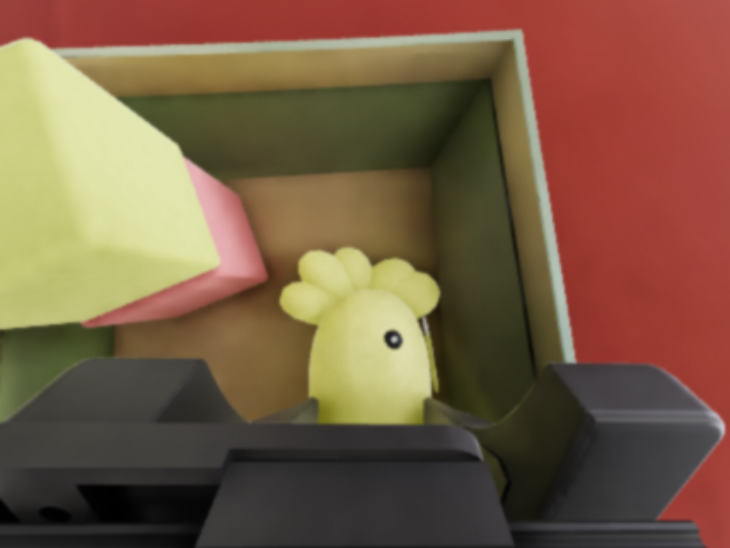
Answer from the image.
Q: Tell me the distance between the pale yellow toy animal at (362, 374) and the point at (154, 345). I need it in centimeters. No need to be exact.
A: 14cm
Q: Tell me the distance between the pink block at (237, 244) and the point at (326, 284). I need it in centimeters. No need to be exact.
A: 5cm
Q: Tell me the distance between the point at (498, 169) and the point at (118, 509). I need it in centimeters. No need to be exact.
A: 17cm
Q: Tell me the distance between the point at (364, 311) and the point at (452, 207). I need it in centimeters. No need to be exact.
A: 9cm
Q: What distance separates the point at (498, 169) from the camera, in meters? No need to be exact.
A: 0.15m
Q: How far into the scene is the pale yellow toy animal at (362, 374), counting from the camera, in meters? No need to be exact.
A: 0.13m
